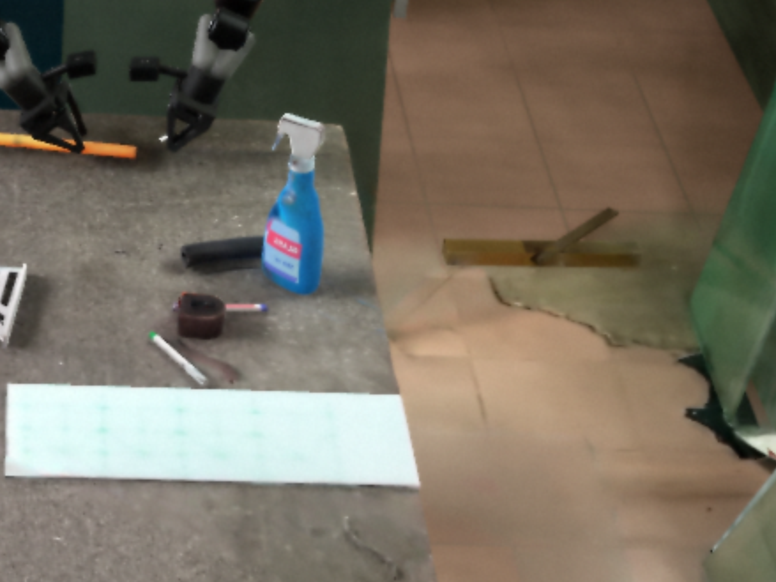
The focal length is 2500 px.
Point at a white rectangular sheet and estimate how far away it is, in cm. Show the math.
Pixel: (326, 448)
Opposite edges: (5, 431), (411, 443)
Size in the image = √((411 − 5)² + (443 − 431)²) = 406 px
Physical size ≈ 51.7 cm
Distance = focal length × physical size ÷ size in the image = 2500 × 51.7 ÷ 406 = 318.3 cm
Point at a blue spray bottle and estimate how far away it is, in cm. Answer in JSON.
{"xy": [304, 245], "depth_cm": 344.9}
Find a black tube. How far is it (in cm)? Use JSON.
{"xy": [193, 255], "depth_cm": 351.0}
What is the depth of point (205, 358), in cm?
333.9
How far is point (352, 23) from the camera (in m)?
4.573
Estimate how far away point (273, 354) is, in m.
3.364
